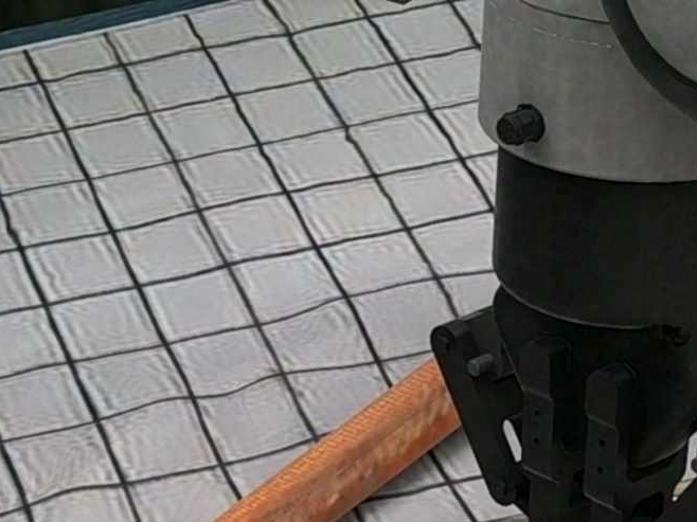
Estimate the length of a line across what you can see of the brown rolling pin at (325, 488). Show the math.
Actual span: about 2.6 cm
Edges: (300, 455), (344, 513)
Apparent span = sqrt((344 - 300)^2 + (513 - 455)^2) = 73 px
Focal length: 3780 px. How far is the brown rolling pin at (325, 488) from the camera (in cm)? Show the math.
Distance = focal length * actual span / apparent span = 3780 * 2.6 / 73 = 134.6 cm
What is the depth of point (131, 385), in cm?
145.8
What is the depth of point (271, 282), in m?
1.52
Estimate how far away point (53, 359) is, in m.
1.48
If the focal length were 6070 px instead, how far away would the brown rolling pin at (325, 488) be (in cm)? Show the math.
Distance = focal length * actual span / apparent span = 6070 * 2.6 / 73 = 216.2 cm
